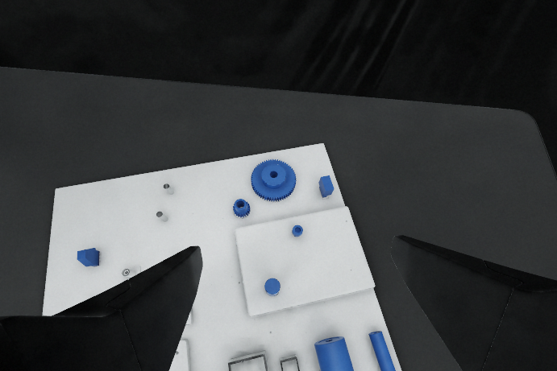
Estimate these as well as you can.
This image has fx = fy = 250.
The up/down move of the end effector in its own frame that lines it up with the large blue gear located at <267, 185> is 1.0 in down.
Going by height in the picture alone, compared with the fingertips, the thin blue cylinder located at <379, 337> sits lower.
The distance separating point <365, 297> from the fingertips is 8.8 in.
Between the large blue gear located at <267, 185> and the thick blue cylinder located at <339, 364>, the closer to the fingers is the thick blue cylinder.
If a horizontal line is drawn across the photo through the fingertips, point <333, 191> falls above it.
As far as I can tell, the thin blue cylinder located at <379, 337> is 10.5 in from the camera.
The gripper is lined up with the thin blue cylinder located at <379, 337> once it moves 4.2 in right and 6.5 in down.
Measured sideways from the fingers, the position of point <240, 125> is 2.2 in left.
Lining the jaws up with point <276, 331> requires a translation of 0.2 in left and 6.7 in down.
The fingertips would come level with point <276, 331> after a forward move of 4.5 in.
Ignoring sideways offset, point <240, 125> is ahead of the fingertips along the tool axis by 12.6 in.
